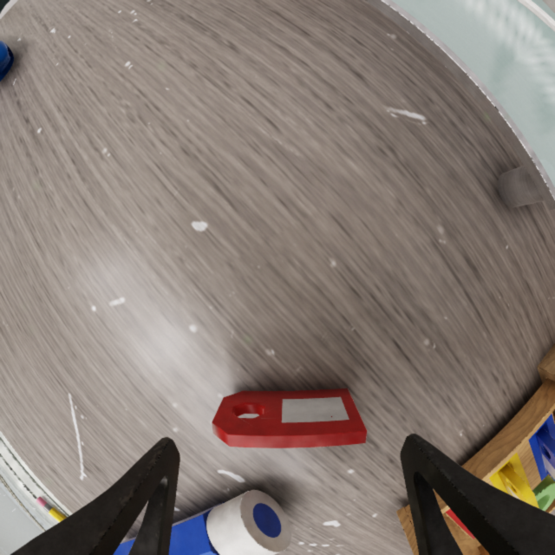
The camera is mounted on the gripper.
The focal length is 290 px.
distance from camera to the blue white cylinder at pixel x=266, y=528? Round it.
about 11 cm
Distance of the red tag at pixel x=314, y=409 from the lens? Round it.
about 11 cm
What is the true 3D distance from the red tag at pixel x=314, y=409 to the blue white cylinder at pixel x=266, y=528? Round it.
about 8 cm
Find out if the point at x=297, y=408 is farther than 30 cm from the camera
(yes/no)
no
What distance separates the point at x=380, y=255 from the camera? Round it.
about 12 cm
